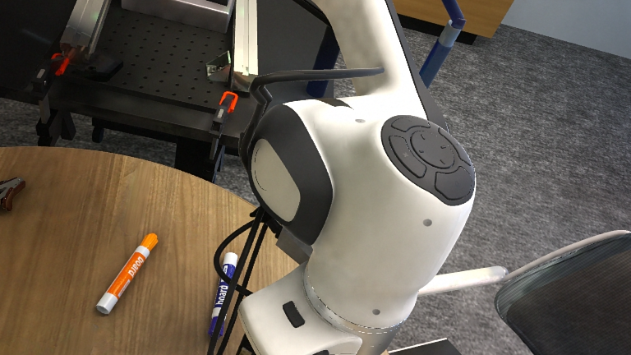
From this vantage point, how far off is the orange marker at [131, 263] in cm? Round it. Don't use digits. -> Sixty-five centimetres.
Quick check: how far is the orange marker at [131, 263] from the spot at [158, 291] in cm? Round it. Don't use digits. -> Five centimetres.
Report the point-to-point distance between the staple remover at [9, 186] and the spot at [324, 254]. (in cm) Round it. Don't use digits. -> Fifty-one centimetres.
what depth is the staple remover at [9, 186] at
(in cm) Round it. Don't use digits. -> Sixty-seven centimetres.
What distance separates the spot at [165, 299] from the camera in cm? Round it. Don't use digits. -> Sixty-five centimetres.
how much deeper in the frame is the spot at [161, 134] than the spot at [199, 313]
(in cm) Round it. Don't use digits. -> One hundred three centimetres.
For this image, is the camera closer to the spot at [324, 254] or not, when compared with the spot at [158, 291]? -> Yes.
